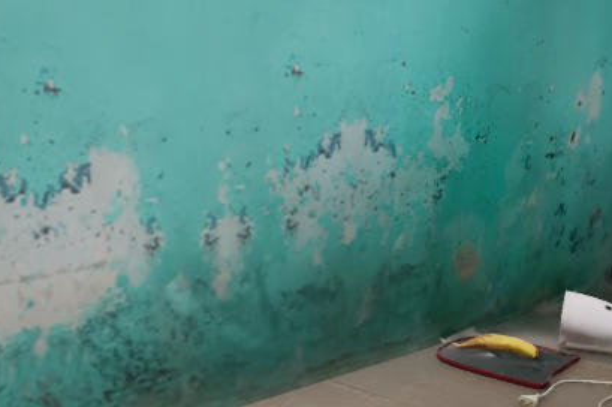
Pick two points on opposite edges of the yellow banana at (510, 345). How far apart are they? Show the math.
Actual size ≈ 13.9 cm
Edge pixels: (468, 340), (536, 349)
Size in pixels = √((536 − 468)² + (349 − 340)²) = 69 px
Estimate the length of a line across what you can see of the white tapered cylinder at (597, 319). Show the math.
Actual size ≈ 10.4 cm
Edge pixels: (592, 349), (601, 299)
Size in pixels = √((601 − 592)² + (349 − 299)²) = 51 px
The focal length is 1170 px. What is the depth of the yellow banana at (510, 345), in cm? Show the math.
Distance = focal length × actual size ÷ size in pixels = 1170 × 13.9 ÷ 69 = 235.7 cm
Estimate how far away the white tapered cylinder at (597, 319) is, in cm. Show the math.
Distance = focal length × actual size ÷ size in pixels = 1170 × 10.4 ÷ 51 = 238.6 cm
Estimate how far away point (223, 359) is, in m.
2.025
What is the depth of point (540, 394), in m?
2.157
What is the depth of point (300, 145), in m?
2.041
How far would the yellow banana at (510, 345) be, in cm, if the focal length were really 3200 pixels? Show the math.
Distance = focal length × actual size ÷ size in pixels = 3200 × 13.9 ÷ 69 = 644.6 cm
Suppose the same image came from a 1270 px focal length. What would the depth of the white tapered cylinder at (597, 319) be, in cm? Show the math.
Distance = focal length × actual size ÷ size in pixels = 1270 × 10.4 ÷ 51 = 259.0 cm
